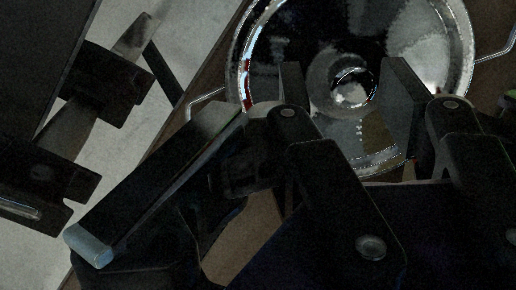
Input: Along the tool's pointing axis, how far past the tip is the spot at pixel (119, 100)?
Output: 6.4 cm
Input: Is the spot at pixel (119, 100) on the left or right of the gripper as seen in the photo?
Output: left
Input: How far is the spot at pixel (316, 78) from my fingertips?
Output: 1.1 cm
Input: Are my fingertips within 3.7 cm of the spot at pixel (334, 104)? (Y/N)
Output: Y
